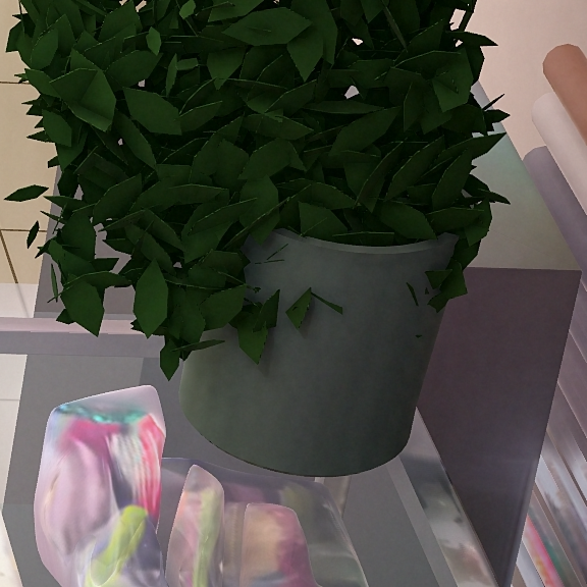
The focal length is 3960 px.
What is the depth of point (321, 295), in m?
3.37
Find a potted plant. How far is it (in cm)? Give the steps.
Location: (305, 294)
Edges: (50, 238), (482, 238)
Apparent span = 482 − 50 = 432 px
Real span ≈ 36.9 cm
Depth = focal length × real span ÷ apparent span = 3960 × 36.9 ÷ 432 = 338.2 cm
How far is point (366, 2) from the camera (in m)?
3.24
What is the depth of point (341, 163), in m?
3.35
